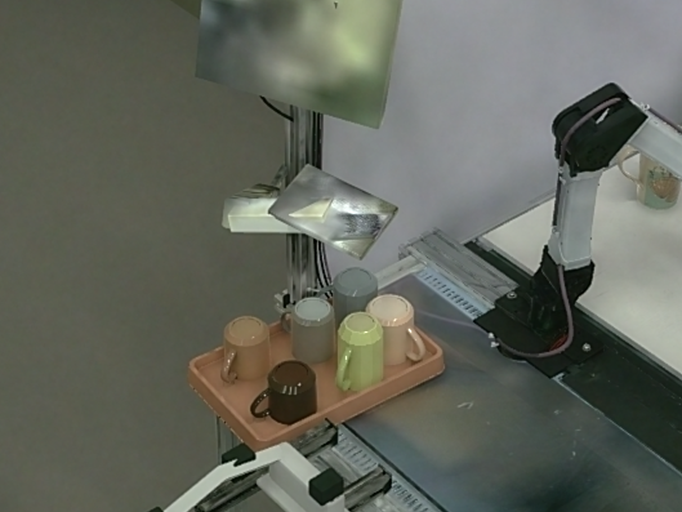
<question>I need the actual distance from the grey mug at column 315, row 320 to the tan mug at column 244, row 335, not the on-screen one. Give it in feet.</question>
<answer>Looks like 0.4 feet.</answer>
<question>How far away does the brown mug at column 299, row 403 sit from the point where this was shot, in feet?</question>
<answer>The depth is 7.4 feet.</answer>
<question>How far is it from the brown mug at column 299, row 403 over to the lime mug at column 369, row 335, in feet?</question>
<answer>The distance is about 0.5 feet.</answer>
